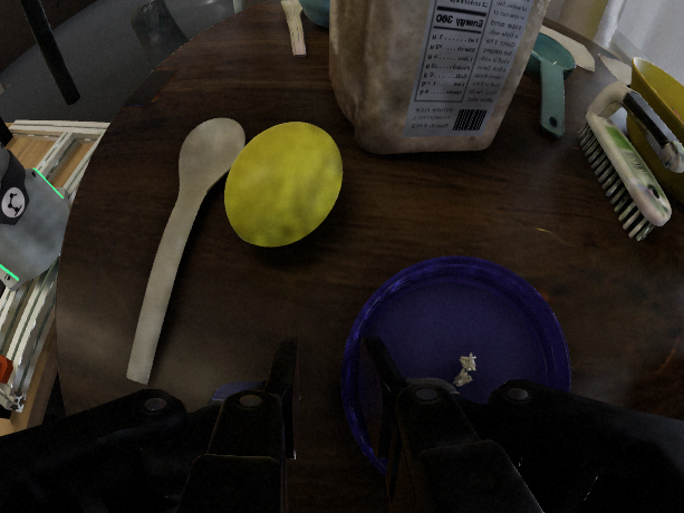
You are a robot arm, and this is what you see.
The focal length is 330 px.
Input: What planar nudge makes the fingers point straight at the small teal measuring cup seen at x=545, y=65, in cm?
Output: right by 19.4 centimetres, up by 17.8 centimetres
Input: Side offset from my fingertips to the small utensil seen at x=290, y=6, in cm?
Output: left by 3.0 centimetres
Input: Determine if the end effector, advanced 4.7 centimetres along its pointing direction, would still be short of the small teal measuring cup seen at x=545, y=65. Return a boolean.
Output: true
